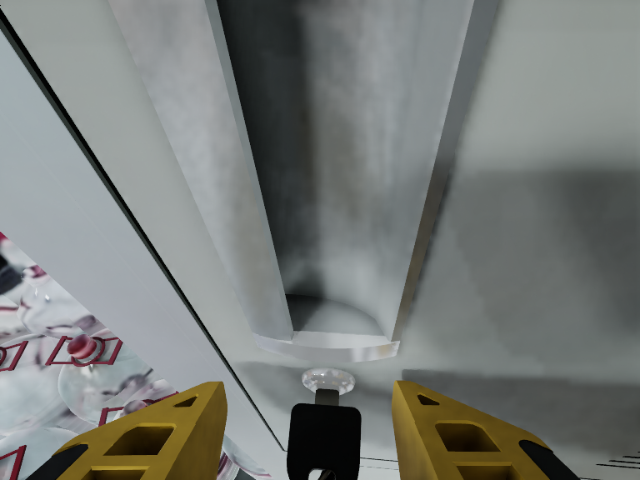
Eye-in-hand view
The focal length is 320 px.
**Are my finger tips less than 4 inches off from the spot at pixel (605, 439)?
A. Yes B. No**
B.

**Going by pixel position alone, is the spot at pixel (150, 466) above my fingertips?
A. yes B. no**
B.

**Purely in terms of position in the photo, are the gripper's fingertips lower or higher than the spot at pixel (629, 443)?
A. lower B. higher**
B.

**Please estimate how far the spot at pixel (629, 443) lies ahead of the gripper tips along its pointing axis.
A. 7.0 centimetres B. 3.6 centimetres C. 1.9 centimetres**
C.

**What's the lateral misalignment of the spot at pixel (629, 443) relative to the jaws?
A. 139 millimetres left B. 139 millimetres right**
B.

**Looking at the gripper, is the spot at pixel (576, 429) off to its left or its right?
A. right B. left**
A.

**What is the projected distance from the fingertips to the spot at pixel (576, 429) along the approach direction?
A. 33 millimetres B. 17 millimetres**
B.

